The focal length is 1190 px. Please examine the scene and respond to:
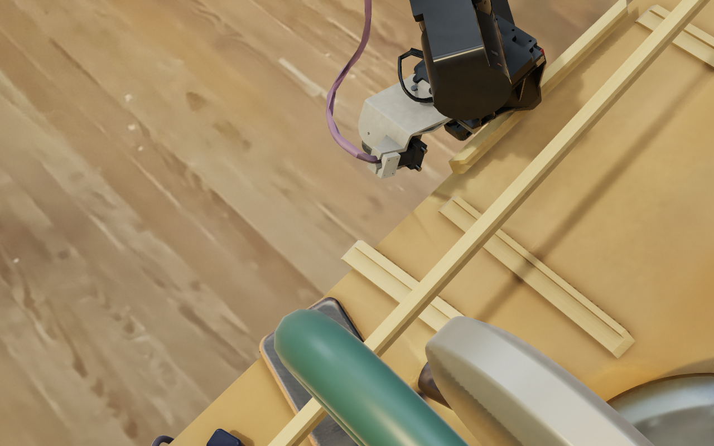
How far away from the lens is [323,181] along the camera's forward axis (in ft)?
7.026

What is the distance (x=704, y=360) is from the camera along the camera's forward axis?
92.4cm

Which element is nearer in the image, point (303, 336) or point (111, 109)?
point (303, 336)

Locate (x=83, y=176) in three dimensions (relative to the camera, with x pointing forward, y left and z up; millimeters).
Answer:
(2325, 536, 91)

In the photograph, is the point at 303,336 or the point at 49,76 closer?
the point at 303,336

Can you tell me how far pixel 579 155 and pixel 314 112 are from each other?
47.93 inches

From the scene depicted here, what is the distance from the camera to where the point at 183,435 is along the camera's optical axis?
103.2 centimetres

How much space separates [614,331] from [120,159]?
5.045 ft

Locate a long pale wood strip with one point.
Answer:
[409,314]

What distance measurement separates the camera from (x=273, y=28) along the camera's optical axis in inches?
93.28

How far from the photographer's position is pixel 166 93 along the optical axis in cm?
236.9

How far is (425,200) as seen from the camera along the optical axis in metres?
1.077

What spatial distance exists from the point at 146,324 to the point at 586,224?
4.072 feet

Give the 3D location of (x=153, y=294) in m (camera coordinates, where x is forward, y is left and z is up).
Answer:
(2.132, 0.367, -0.128)

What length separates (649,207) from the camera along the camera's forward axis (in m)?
1.005

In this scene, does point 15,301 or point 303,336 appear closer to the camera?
point 303,336

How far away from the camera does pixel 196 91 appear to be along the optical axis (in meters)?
2.348

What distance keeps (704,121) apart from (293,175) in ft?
3.978
